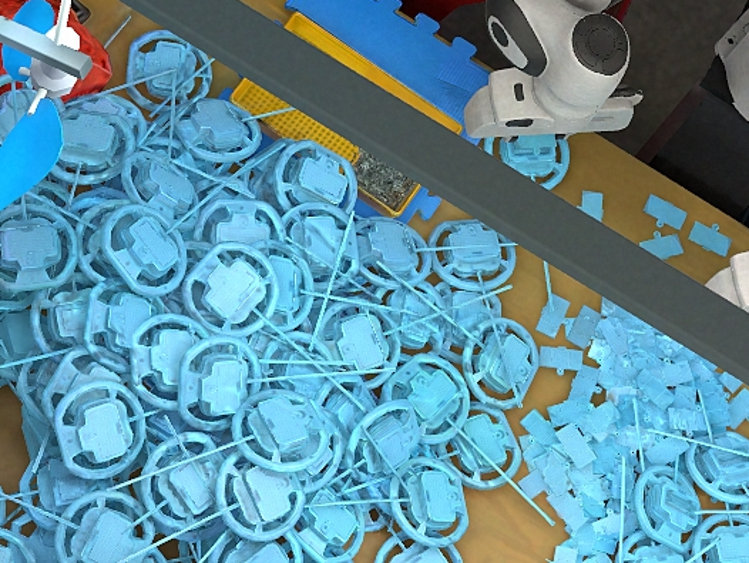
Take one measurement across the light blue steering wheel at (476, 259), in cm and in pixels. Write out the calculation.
Real size ≈ 10.9 cm
Edges: (431, 232), (507, 279)
Size in the image = √((507 - 431)² + (279 - 232)²) = 89 px
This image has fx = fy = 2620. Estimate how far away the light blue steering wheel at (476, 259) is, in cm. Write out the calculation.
Distance = focal length × real size / size in the image = 2620 × 10.9 / 89 = 320.9 cm
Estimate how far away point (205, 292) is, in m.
2.919
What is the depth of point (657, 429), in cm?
314.7
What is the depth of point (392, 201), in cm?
314.9
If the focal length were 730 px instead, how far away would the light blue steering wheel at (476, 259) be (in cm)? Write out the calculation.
Distance = focal length × real size / size in the image = 730 × 10.9 / 89 = 89.4 cm
